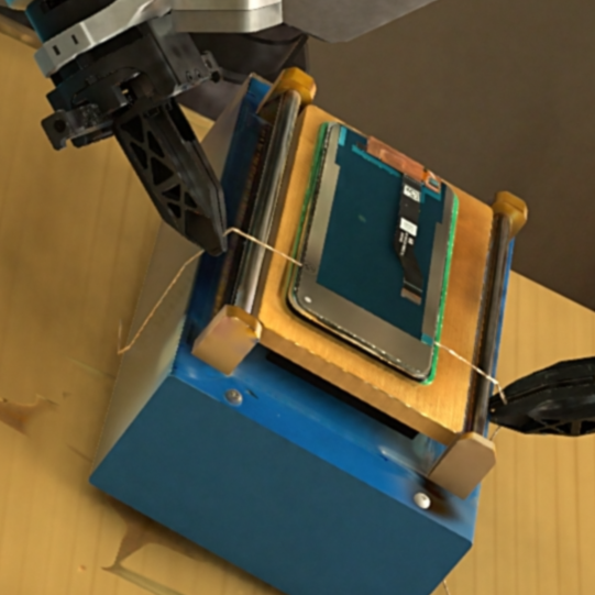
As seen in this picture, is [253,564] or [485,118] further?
[485,118]

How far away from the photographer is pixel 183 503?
61.45 inches

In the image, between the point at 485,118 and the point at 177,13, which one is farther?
the point at 485,118

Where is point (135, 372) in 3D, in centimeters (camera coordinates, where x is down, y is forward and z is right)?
(3.5, 158.9, -7.5)

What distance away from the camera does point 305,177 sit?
1.643 m

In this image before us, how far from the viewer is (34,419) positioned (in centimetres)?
158.9

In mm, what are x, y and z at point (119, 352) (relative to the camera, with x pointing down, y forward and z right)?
(27, 1644, -86)

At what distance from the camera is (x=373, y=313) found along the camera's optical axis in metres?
1.578

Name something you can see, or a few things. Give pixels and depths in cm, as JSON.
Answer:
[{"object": "phone screen", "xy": [399, 254], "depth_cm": 162.3}]

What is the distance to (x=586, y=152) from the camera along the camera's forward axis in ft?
8.754

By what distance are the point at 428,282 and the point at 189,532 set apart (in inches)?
6.69

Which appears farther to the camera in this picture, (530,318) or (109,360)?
(530,318)

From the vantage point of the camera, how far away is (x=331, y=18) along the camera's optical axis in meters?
1.869

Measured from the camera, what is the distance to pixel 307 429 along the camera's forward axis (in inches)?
60.86

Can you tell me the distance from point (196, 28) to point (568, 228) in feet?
3.943

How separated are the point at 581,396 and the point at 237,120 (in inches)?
8.96

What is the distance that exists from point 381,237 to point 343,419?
0.108 m

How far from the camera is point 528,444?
70.29 inches
